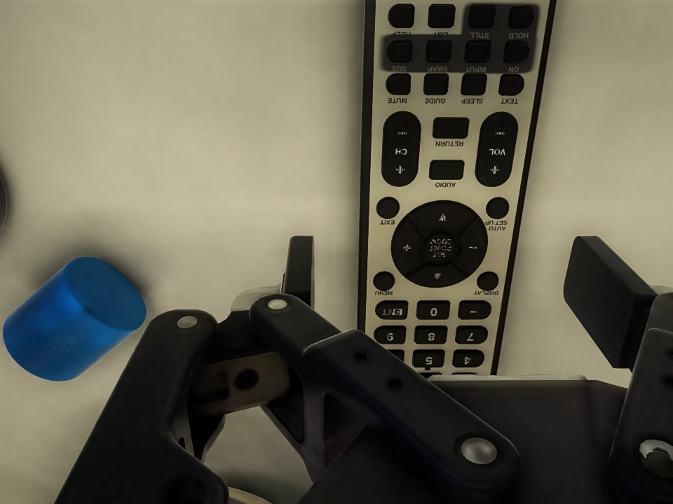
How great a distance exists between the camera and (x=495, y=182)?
160mm

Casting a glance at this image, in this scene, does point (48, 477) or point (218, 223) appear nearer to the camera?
point (218, 223)

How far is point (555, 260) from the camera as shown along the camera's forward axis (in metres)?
0.20

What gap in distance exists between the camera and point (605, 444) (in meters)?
0.09

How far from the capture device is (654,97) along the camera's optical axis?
0.568 feet

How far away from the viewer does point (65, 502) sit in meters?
0.07

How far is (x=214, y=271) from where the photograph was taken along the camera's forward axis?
0.20 metres

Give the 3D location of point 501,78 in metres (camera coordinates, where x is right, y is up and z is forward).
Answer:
(0.045, 0.047, 0.148)

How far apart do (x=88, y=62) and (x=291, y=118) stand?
0.205 feet

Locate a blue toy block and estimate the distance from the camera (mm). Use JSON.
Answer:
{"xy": [86, 292], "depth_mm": 177}

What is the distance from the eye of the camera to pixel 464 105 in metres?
0.15

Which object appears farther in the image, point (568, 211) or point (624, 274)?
point (568, 211)

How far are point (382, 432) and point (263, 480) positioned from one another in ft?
0.60

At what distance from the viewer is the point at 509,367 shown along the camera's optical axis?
22.0cm

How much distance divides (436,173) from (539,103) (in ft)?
0.11

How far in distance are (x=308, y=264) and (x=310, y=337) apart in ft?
0.12

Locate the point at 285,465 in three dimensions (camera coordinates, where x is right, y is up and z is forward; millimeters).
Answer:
(-22, -94, 242)

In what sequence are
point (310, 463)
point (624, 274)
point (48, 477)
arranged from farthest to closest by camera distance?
point (48, 477) > point (624, 274) > point (310, 463)
